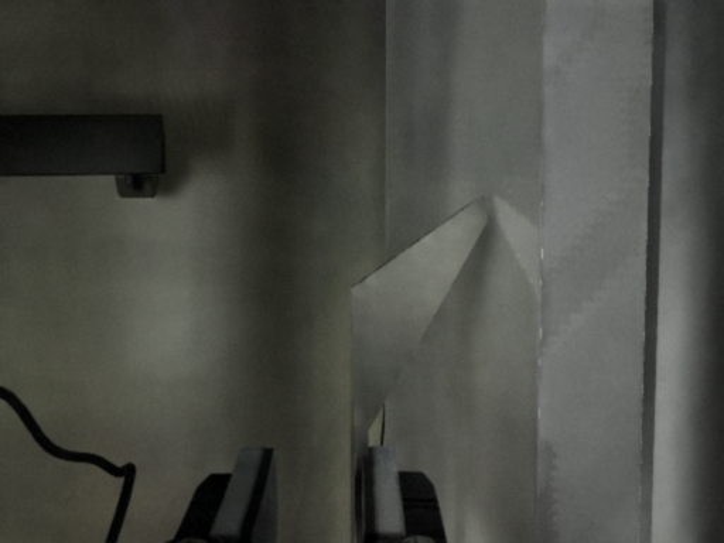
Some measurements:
So how far away from us is the spot at (300, 276) in this picture? [cm] Leave out the unit.
Answer: 99.4
is the spot at (321, 318) closer than 70 cm to the camera
Write 1 for yes and 0 for no.
Answer: 0
What's the camera's distance to the spot at (17, 471)? [cm] Leave out the unit.
Answer: 97.9
What's the depth of the spot at (226, 324) in this frame? [cm] Leave out the unit.
Answer: 99.0
closer one? the spot at (16, 335) / the spot at (567, 252)
Answer: spot at (567, 252)
